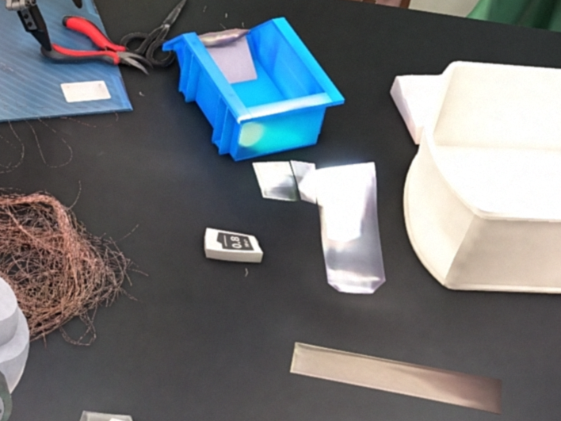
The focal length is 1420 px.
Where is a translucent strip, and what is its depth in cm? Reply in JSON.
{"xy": [353, 363], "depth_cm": 136.8}
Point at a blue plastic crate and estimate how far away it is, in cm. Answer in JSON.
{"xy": [278, 97], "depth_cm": 162.3}
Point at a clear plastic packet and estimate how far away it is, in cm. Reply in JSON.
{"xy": [357, 254], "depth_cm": 147.2}
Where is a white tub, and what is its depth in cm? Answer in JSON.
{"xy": [559, 205], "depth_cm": 157.7}
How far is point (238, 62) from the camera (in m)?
1.63
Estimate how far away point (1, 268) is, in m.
1.36
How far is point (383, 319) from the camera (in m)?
1.42
